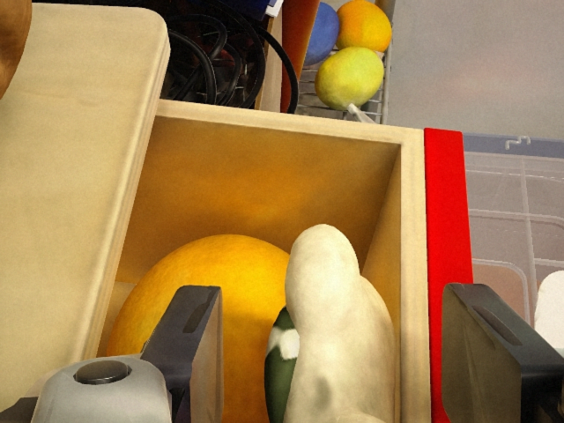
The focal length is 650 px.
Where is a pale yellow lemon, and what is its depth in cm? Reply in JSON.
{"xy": [337, 86], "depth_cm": 71.1}
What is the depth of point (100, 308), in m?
0.115
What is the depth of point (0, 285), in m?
0.113
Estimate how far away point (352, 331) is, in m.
0.107
